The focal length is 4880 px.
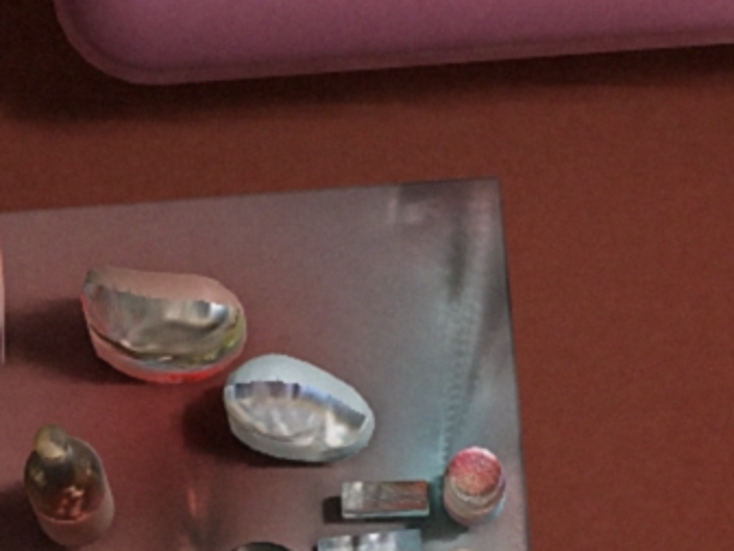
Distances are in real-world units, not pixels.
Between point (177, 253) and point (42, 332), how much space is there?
15.0 centimetres

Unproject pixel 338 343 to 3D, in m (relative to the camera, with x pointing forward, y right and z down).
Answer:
(4.673, -0.027, 0.065)

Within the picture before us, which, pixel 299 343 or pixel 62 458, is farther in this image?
pixel 299 343

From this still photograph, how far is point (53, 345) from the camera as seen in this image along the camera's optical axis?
4675 mm

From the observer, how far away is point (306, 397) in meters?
4.537

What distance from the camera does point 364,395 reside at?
15.291 ft

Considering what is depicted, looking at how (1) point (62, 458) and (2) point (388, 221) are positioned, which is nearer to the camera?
(1) point (62, 458)

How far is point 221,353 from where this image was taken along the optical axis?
15.134 ft

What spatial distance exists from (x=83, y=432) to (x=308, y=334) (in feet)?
0.768

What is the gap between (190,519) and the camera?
463.4cm

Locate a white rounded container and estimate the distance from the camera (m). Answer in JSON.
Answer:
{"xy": [325, 410], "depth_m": 4.557}

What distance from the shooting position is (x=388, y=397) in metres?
4.660

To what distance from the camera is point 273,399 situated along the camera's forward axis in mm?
4522

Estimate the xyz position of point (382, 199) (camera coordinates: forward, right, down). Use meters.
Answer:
(4.706, 0.015, -0.073)

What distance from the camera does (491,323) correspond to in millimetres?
4676

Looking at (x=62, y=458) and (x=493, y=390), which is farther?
(x=493, y=390)

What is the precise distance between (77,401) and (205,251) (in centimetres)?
19.1

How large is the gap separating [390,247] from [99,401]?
0.318 meters
